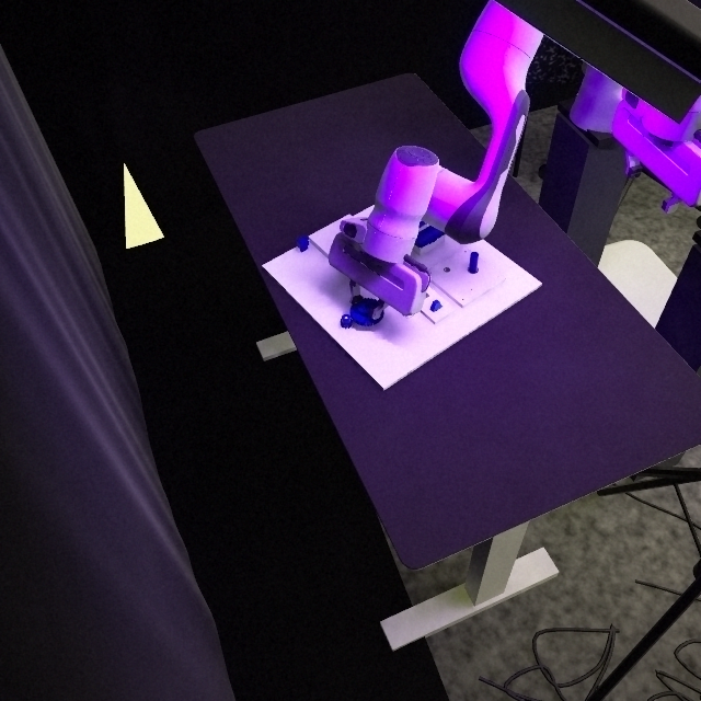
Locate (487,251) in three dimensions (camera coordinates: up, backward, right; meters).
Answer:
(0.196, -1.375, 0.271)

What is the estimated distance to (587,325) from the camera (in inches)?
49.38

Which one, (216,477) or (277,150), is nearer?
(277,150)

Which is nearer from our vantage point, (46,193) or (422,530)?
(422,530)

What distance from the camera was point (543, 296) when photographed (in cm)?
130.3

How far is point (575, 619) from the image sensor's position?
165.7cm

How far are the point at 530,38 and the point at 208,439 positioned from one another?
136.3cm

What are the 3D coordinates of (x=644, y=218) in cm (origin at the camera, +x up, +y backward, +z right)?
(47.6, -250.9, 106.0)

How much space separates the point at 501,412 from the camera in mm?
1149

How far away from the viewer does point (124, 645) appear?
770 mm

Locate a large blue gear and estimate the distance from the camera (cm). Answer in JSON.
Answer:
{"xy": [364, 308], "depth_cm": 125.4}

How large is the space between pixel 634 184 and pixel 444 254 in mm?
1597

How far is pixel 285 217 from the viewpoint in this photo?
58.16 inches

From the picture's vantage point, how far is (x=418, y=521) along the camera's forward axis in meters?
1.036

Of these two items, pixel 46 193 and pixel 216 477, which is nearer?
pixel 46 193

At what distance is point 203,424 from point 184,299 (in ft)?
1.696

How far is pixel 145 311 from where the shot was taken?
7.636 ft

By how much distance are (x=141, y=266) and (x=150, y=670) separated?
182.8 cm
